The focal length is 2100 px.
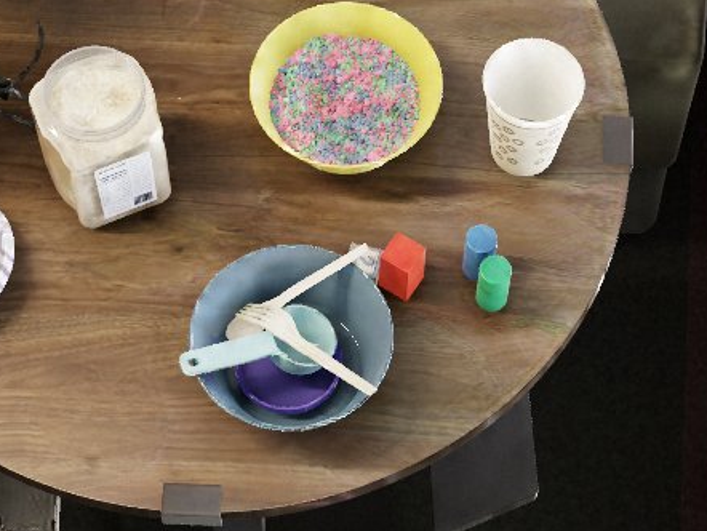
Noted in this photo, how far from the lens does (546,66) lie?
1.89 m

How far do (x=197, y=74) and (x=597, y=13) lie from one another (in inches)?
15.34

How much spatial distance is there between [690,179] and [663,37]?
60.0 cm

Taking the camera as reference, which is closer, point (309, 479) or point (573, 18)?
point (309, 479)

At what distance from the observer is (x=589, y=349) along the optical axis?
301.9 centimetres

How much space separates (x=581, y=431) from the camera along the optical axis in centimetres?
296.4

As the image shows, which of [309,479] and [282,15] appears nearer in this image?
[309,479]

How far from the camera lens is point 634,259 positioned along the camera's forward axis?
10.110ft

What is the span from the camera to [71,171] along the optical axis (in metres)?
1.81

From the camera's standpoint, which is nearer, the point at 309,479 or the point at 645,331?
the point at 309,479

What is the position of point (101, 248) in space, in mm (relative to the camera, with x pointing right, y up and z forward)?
(-228, 15, 1902)

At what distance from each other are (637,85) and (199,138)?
829 mm

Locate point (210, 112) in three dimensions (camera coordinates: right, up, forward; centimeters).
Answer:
(-13.4, 14.3, 196.5)

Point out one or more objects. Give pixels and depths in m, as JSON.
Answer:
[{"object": "patterned cup", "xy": [520, 90], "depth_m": 1.920}, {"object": "large jar", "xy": [99, 168], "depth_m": 1.816}, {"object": "yellow bowl", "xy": [317, 21], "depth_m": 1.946}]

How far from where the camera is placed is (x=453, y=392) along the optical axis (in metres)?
1.84

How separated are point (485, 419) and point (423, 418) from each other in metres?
0.06

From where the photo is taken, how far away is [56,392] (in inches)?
72.43

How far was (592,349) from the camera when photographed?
301.9 cm
